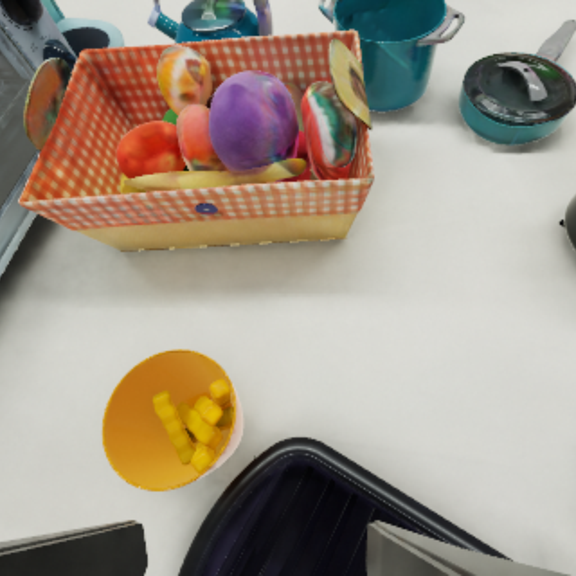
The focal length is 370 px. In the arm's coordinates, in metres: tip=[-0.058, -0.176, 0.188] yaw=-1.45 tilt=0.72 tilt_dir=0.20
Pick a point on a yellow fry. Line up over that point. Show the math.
Yellow fry: at (202, 434)
Going straight down, the gripper lands at: (315, 494)
Offset right in the image: about -0.071 m
Offset up in the image: about 0.036 m
Image right, in the arm's axes = (cos(yaw), sin(yaw)) = (cos(-1.45), sin(-1.45)) = (0.121, -0.993)
Image up, in the arm's axes = (-sin(yaw), cos(yaw)) = (0.993, 0.121)
Move = offset right * image right + offset up * image up = -0.071 * (0.121, -0.993) + 0.036 * (0.993, 0.121) = (0.027, 0.075) m
New position = tip + move = (-0.058, -0.176) + (0.027, 0.075) = (-0.031, -0.101) m
Distance to move = sqrt(0.027^2 + 0.075^2) = 0.080 m
Lined up already (within 0.02 m)? 0.080 >= 0.02, so no
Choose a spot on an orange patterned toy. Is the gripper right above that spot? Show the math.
Orange patterned toy: at (173, 71)
Going straight down, the gripper lands at: (315, 494)
Offset right in the image: about -0.115 m
Offset up in the image: about 0.318 m
Image right, in the arm's axes = (cos(yaw), sin(yaw)) = (cos(-1.45), sin(-1.45)) = (0.121, -0.993)
Image up, in the arm's axes = (-sin(yaw), cos(yaw)) = (0.993, 0.121)
Move = offset right * image right + offset up * image up = -0.115 * (0.121, -0.993) + 0.318 * (0.993, 0.121) = (0.302, 0.153) m
New position = tip + move = (-0.058, -0.176) + (0.302, 0.153) = (0.244, -0.023) m
Distance to move = sqrt(0.302^2 + 0.153^2) = 0.339 m
Lined up (within 0.02 m)? 0.339 >= 0.02, so no
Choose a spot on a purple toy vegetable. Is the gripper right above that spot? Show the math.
Purple toy vegetable: at (263, 108)
Going straight down, the gripper lands at: (315, 494)
Offset right in the image: about -0.032 m
Offset up in the image: about 0.257 m
Image right, in the arm's axes = (cos(yaw), sin(yaw)) = (cos(-1.45), sin(-1.45)) = (0.121, -0.993)
Image up, in the arm's axes = (-sin(yaw), cos(yaw)) = (0.993, 0.121)
Move = offset right * image right + offset up * image up = -0.032 * (0.121, -0.993) + 0.257 * (0.993, 0.121) = (0.251, 0.063) m
New position = tip + move = (-0.058, -0.176) + (0.251, 0.063) = (0.193, -0.113) m
Distance to move = sqrt(0.251^2 + 0.063^2) = 0.259 m
Lined up (within 0.02 m)? 0.259 >= 0.02, so no
